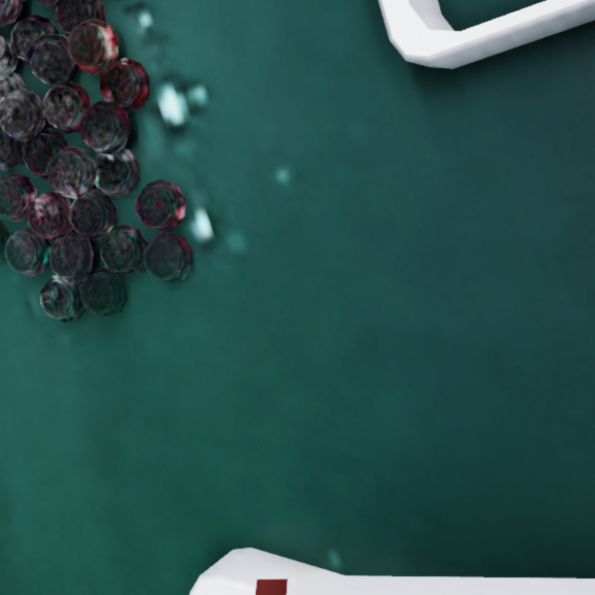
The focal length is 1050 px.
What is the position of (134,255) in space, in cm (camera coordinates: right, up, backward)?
(-3.3, 0.8, -21.0)

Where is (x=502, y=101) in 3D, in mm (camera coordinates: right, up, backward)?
(36, 34, -182)

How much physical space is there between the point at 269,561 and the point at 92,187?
83 millimetres

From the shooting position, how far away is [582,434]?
0.18 metres

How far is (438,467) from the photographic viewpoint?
0.640 feet

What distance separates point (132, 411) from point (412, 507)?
0.06 metres

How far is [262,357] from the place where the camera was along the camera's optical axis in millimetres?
206

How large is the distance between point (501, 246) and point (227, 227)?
5.4 centimetres

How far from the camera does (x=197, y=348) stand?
0.21m

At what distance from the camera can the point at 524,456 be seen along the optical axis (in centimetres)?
18.8

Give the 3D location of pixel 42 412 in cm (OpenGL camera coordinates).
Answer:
(-5.6, -2.5, -22.9)

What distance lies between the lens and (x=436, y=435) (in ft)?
0.64

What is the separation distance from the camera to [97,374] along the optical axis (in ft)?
0.73

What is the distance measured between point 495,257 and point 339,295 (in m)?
0.03

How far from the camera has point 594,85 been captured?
6.92 inches

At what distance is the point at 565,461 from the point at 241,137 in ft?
0.28

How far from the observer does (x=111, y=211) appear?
0.701 feet
